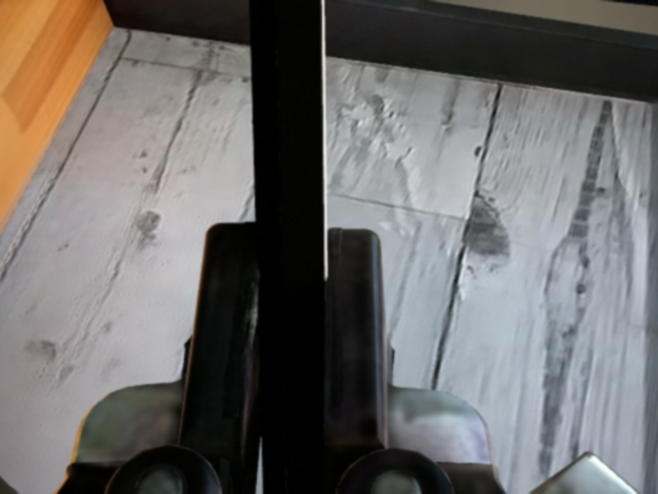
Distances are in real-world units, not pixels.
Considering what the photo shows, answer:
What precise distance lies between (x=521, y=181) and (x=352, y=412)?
35.3 cm

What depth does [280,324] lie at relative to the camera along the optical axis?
0.12 m

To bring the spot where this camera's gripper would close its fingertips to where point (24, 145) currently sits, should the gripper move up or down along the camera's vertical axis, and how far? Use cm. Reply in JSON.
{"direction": "up", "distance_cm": 5.7}

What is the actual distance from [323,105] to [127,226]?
34.4cm

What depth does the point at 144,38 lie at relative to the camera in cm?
50.7

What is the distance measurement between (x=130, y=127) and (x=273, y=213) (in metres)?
0.38

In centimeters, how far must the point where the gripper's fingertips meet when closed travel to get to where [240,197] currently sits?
31.6

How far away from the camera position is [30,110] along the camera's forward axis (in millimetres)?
446

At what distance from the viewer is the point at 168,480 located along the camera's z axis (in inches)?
3.41

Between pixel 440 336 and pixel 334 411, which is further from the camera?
pixel 440 336

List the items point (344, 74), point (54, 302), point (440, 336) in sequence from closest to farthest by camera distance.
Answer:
1. point (440, 336)
2. point (54, 302)
3. point (344, 74)

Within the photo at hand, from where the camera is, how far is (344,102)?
1.537ft

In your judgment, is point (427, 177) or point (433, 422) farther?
point (427, 177)

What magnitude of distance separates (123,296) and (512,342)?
0.18m

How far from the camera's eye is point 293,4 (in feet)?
0.34

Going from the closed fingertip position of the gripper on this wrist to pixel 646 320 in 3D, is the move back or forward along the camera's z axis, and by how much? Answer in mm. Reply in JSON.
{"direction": "forward", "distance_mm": 258}

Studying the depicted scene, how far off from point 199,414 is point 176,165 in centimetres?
37.0

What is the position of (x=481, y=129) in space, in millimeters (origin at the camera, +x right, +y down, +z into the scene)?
(81, -62, 451)

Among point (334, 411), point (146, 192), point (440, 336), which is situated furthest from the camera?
point (146, 192)

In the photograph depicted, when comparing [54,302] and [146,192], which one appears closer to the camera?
[54,302]

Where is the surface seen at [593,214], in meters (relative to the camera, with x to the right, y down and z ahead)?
(0.130, -0.016, 0.418)

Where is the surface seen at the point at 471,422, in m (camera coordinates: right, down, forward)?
(0.016, 0.020, 0.098)

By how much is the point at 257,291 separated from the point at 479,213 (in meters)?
0.33

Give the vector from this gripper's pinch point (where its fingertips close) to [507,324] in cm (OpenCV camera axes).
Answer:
(8.6, 3.1, 26.2)

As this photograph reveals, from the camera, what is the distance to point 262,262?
114 mm

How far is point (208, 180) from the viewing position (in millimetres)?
447

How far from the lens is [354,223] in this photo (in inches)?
16.76
